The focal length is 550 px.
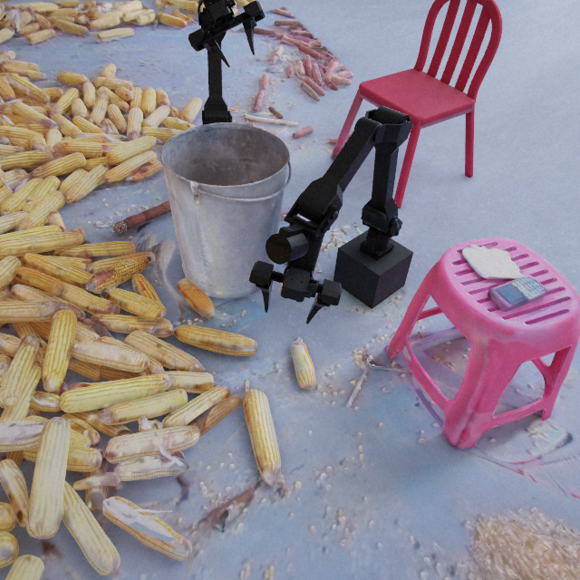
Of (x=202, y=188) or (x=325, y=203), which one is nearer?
(x=325, y=203)

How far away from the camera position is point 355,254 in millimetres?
1412

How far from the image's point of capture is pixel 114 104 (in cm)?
215.0

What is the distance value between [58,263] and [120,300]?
8.48 inches

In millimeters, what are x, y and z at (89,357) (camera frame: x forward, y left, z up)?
(1187, 435, -146)

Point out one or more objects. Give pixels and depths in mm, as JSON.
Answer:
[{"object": "red chair", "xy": [426, 92], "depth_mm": 1756}, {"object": "keypad phone", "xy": [508, 292], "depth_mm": 1032}, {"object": "pink plastic stool", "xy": [476, 403], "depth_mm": 1077}, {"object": "ear", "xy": [307, 380], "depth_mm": 1222}]

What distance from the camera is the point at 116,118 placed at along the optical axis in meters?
2.043

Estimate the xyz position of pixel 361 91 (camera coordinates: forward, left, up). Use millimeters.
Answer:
(1778, -231, 644)

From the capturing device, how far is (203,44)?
1295 millimetres

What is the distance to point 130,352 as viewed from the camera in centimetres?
118.9

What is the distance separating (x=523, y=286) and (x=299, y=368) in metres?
0.504

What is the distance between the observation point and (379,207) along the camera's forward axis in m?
1.284

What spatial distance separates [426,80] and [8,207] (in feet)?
4.532

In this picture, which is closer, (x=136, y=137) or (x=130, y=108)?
(x=136, y=137)

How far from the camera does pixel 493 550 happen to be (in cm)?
100.1

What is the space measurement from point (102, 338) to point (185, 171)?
478 millimetres

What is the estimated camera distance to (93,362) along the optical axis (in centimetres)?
119.2

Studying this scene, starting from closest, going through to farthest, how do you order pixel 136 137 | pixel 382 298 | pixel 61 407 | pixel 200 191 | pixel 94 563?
1. pixel 94 563
2. pixel 61 407
3. pixel 200 191
4. pixel 382 298
5. pixel 136 137
